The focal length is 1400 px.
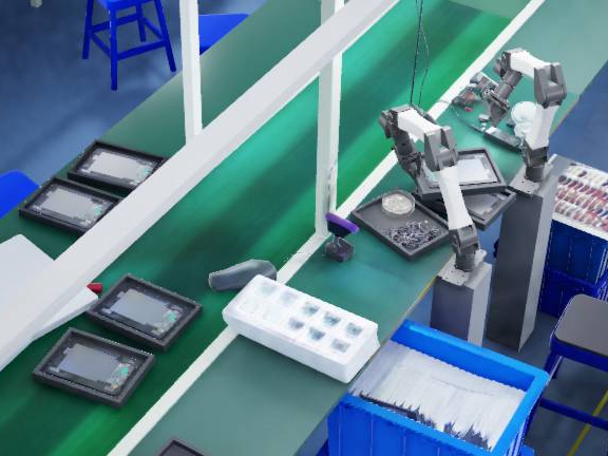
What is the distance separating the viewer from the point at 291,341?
408.6cm

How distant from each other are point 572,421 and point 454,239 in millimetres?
1015

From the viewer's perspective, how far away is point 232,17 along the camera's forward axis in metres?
6.317

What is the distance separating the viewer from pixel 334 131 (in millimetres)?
4405

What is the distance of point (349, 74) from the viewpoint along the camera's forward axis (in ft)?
17.816

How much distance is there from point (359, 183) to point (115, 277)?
0.951m

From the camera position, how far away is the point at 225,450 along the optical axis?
12.888 feet

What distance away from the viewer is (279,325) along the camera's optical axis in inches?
162.81

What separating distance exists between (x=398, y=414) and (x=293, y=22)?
2.140 metres

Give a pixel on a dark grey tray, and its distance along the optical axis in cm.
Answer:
(493, 188), 472.6 cm

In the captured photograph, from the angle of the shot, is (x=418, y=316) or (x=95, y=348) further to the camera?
(x=418, y=316)

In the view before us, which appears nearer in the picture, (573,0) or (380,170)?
(380,170)

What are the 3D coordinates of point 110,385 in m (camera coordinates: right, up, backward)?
(-0.568, -0.463, -4.090)

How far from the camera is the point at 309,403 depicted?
4.072 meters

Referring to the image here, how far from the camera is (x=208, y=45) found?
6.129m

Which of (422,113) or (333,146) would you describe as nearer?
(333,146)

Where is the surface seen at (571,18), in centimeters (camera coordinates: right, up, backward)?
(110.6, 86.6, -577.8)

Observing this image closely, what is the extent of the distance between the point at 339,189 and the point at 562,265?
100.4cm
